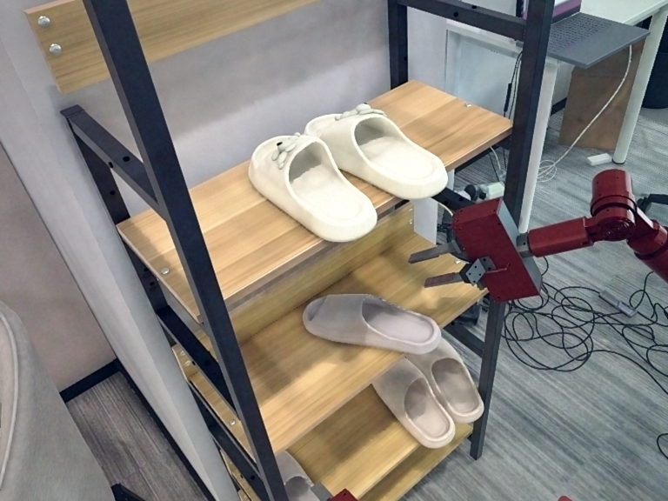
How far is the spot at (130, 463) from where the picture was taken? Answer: 1.69 metres
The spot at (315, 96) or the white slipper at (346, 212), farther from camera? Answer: the spot at (315, 96)
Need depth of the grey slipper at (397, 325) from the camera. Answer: 1.08 metres
